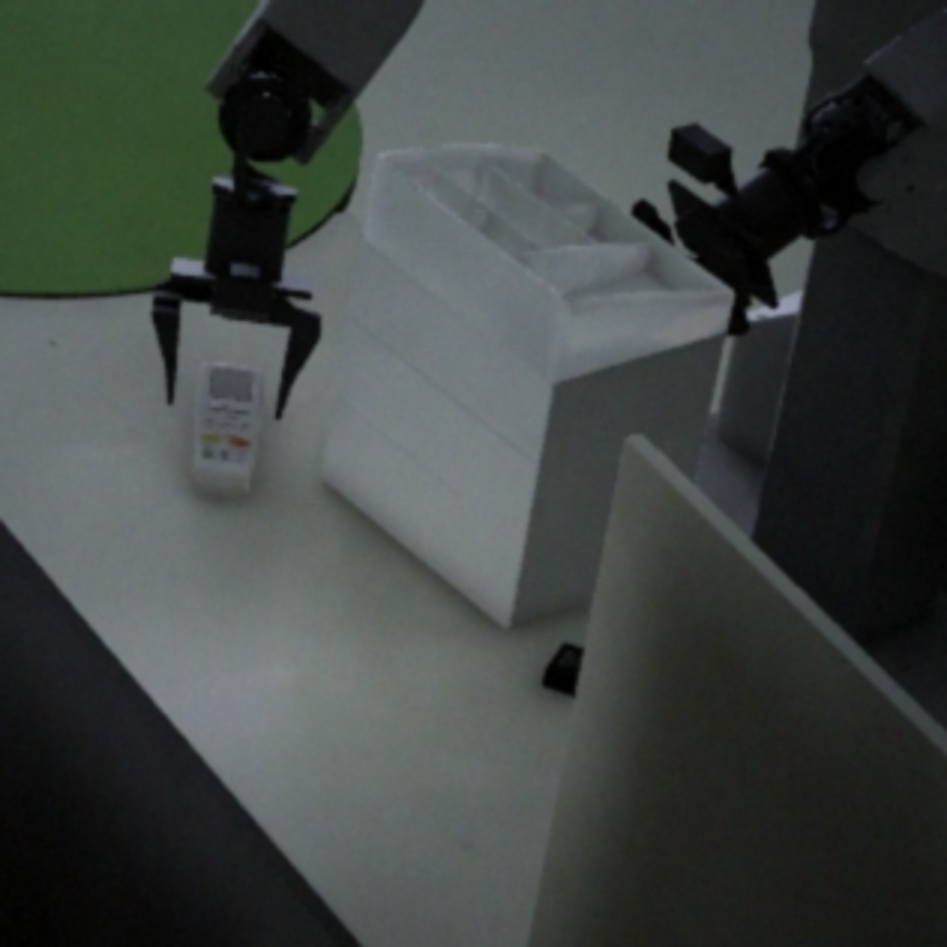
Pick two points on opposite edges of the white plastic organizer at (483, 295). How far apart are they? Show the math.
Physical size ≈ 32.4 cm
Edges: (479, 606), (567, 168)
Size in pixels = sqrt((567 - 479)^2 + (606 - 168)^2) = 447 px
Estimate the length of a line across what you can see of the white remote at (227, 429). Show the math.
Physical size ≈ 4.7 cm
Edges: (191, 425), (257, 434)
Size in pixels = sqrt((257 - 191)^2 + (434 - 425)^2) = 67 px
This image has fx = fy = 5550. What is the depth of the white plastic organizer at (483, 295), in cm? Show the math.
Distance from the camera = focal length * physical size / size in pixels = 5550 * 32.4 / 447 = 402.3 cm
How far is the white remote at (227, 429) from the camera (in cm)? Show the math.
Distance from the camera = focal length * physical size / size in pixels = 5550 * 4.7 / 67 = 389.3 cm
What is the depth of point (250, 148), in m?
3.94
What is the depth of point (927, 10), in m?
4.19
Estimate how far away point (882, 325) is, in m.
4.35
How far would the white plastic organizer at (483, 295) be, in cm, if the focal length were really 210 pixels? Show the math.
Distance from the camera = focal length * physical size / size in pixels = 210 * 32.4 / 447 = 15.2 cm
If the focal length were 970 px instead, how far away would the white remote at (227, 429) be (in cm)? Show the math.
Distance from the camera = focal length * physical size / size in pixels = 970 * 4.7 / 67 = 68.0 cm
